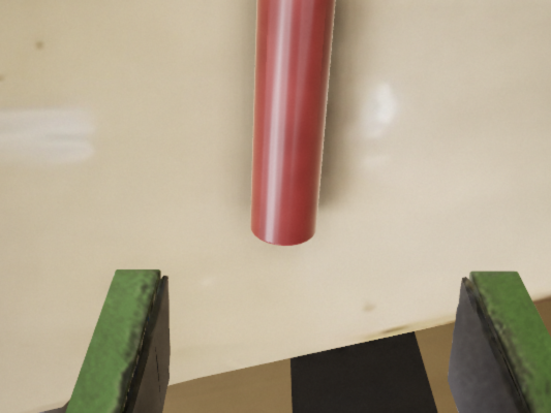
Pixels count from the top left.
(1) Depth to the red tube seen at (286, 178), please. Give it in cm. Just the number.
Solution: 16.2
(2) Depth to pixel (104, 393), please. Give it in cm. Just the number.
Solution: 8.0
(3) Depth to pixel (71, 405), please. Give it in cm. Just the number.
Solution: 7.9
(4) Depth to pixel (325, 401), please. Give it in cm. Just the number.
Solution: 65.8
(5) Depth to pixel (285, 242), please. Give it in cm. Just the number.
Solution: 17.0
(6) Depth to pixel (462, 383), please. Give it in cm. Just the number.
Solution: 10.4
